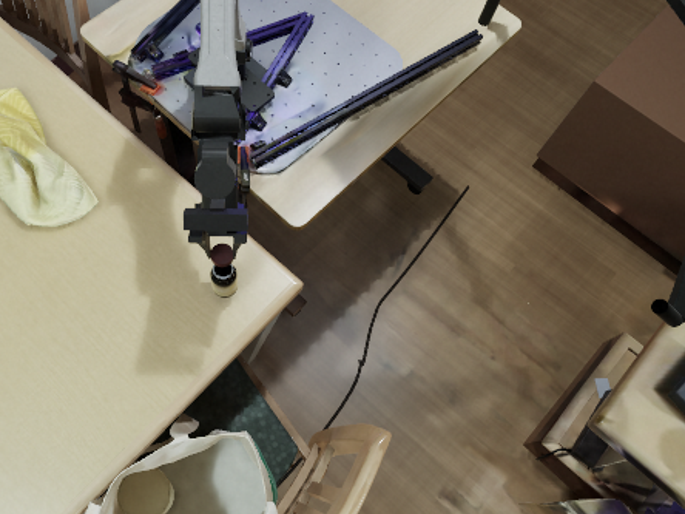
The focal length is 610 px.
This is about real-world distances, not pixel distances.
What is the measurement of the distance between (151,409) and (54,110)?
26.06 inches

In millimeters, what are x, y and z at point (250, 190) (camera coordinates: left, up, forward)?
(185, 133, 1212)

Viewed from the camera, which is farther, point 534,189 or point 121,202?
point 534,189

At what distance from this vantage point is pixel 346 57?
4.430ft

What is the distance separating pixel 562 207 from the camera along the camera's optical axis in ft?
7.21

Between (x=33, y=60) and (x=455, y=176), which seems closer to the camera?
(x=33, y=60)

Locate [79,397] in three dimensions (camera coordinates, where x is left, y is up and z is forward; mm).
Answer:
(450, -241, 1009)

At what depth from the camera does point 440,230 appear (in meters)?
2.10

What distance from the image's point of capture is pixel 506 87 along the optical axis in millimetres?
2379

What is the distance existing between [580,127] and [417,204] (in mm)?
550

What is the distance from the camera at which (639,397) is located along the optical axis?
1482 millimetres

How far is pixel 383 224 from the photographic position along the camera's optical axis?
81.96 inches

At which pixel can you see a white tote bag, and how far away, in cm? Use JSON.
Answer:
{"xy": [227, 483], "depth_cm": 127.0}

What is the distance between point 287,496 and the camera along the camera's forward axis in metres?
1.31

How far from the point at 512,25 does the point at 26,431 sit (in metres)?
1.33

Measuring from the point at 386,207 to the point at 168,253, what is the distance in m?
1.10

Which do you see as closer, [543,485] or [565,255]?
[543,485]

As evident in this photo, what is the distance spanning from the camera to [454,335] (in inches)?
77.17
